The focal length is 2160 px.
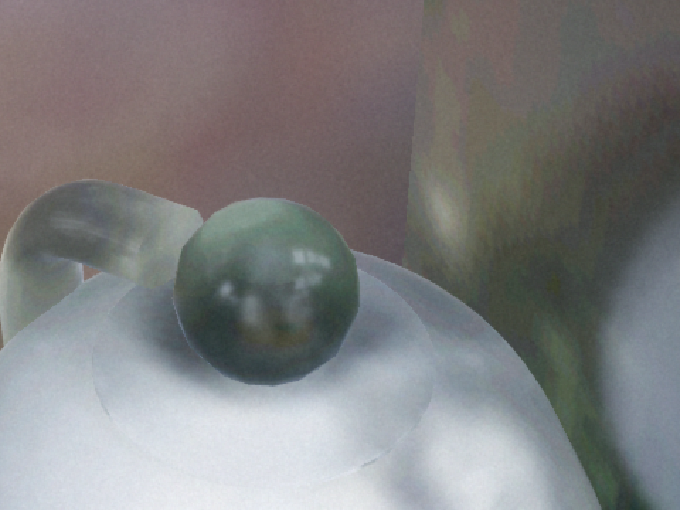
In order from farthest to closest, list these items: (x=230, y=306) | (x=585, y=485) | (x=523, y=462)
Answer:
(x=585, y=485)
(x=523, y=462)
(x=230, y=306)

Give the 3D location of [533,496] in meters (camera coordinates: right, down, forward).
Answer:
(0.032, 0.040, 0.354)

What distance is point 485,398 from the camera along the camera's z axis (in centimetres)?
36.0

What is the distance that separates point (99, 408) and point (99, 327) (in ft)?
0.065

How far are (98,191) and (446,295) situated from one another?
0.218 feet

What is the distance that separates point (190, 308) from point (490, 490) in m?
0.057

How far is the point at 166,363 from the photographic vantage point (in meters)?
0.352

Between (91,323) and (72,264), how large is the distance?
15 mm

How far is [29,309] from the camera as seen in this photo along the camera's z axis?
0.377 metres

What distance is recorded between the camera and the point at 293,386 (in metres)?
0.348

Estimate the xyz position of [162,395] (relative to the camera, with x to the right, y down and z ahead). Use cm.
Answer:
(-2.9, 2.3, 34.6)

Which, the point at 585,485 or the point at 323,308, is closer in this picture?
the point at 323,308

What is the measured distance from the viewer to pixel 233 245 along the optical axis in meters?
0.334

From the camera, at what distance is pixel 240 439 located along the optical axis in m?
0.340

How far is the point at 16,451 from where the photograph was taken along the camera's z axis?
35.0 centimetres

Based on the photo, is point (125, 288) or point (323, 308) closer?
point (323, 308)

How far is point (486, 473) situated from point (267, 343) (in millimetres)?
44

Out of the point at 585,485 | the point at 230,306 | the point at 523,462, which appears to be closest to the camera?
the point at 230,306

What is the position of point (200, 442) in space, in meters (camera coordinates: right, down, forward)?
(-0.022, 0.029, 0.339)

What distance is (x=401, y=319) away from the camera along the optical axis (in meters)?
0.364

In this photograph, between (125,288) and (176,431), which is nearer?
(176,431)

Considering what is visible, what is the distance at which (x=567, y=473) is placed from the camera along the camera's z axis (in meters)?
0.368
